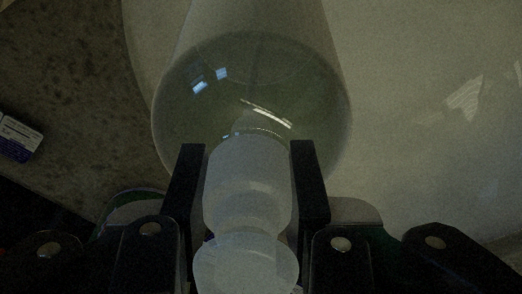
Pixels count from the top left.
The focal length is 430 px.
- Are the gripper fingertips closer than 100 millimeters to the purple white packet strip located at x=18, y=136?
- No.
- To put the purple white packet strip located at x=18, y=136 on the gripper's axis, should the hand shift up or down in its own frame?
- Down.
